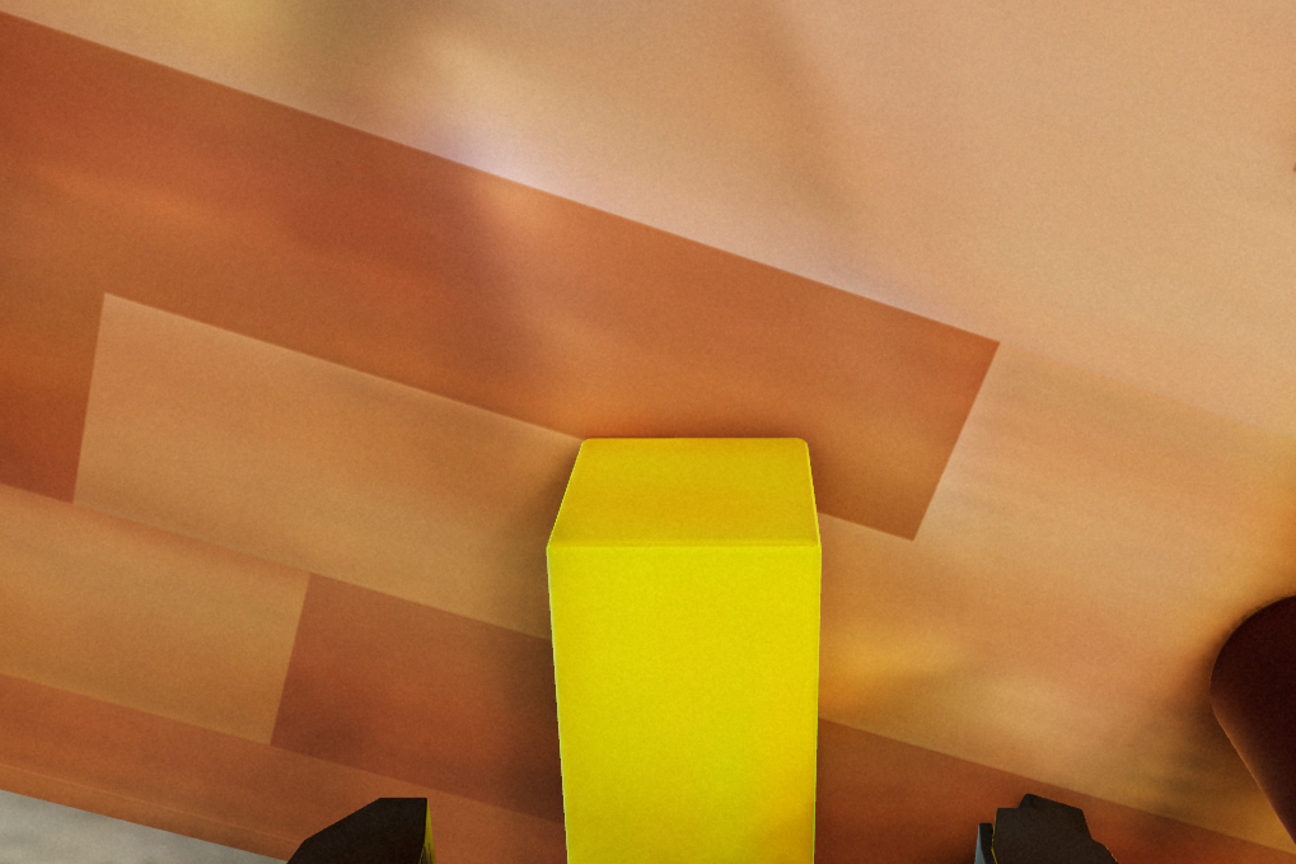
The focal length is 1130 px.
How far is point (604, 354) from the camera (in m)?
0.142
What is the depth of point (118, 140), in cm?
13.3
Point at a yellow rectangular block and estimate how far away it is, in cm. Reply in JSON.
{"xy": [679, 652], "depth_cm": 12.2}
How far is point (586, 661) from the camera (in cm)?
12.3
